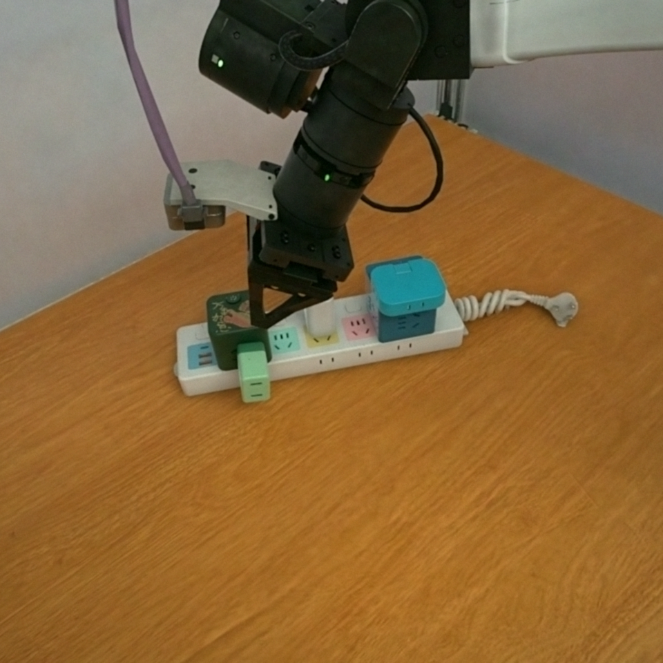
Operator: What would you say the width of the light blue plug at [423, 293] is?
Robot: approx. 6.7 centimetres
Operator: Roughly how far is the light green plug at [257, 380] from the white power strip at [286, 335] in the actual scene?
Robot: approx. 9.8 centimetres
